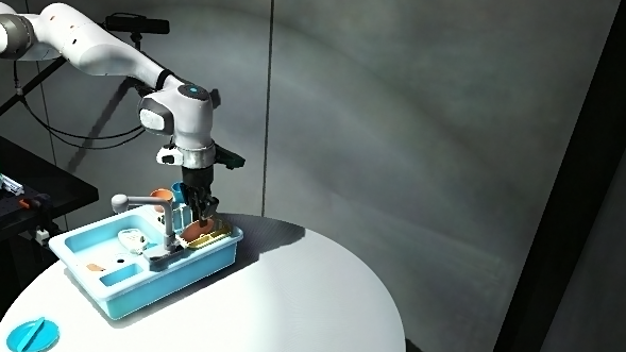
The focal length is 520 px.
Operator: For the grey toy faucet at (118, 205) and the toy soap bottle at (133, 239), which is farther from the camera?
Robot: the toy soap bottle
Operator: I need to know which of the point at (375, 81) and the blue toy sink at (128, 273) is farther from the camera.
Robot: the point at (375, 81)
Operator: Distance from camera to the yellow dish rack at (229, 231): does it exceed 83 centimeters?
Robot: yes
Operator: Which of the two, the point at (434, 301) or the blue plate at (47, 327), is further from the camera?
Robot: the point at (434, 301)
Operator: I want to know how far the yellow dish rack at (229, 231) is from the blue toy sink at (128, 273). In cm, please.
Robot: 26 centimeters
